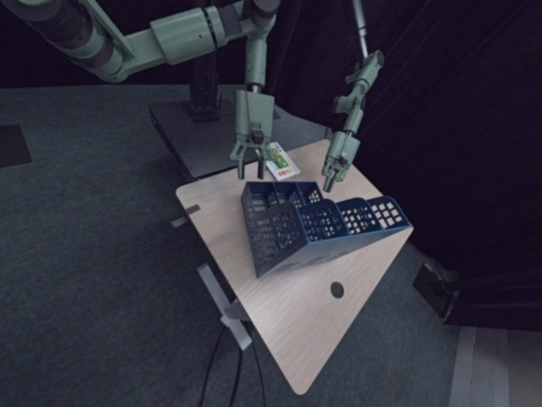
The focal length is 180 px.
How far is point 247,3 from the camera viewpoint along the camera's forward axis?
315 millimetres

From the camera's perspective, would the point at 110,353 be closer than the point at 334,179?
No

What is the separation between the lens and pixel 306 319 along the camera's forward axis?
468 mm

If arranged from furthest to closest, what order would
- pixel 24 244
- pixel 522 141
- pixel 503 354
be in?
pixel 503 354 > pixel 522 141 > pixel 24 244

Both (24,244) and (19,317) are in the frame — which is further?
(24,244)

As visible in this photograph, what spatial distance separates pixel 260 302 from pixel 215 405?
0.729 m

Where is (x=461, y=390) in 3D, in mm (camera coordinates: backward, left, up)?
(-1099, -1169, -1143)

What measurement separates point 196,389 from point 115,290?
580mm

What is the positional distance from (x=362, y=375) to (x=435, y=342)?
69.6 cm

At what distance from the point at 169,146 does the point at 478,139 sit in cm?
196.0

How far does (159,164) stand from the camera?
4.200ft

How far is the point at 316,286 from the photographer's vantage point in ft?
1.714

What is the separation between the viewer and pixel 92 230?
95.2cm

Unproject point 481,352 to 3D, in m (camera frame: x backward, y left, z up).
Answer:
(-1.200, -1.406, -0.993)

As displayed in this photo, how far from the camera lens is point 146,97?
157.5cm

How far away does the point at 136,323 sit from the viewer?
0.823 meters

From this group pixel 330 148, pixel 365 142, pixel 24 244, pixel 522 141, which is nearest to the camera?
pixel 330 148

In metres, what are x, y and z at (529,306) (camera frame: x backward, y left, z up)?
(-1.003, -1.446, -0.575)

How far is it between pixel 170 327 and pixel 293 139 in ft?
6.112

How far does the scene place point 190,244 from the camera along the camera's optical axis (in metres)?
1.073

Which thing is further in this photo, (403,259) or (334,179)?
(403,259)

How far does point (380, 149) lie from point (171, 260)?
1.871 meters

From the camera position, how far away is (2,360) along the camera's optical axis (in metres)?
0.658
